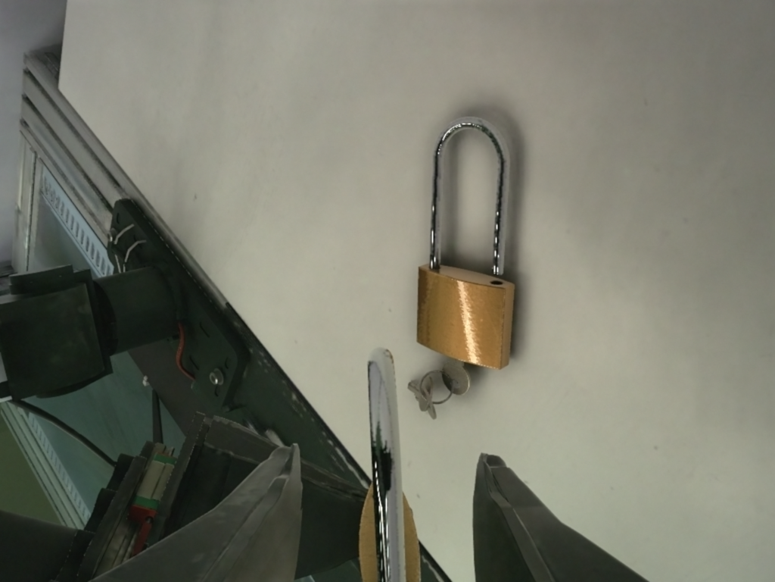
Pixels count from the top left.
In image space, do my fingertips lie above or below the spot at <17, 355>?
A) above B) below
B)
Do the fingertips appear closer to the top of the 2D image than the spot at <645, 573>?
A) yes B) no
A)
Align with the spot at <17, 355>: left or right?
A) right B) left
B)
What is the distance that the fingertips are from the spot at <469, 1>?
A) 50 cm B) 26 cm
B)
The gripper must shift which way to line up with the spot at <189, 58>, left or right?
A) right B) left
B)
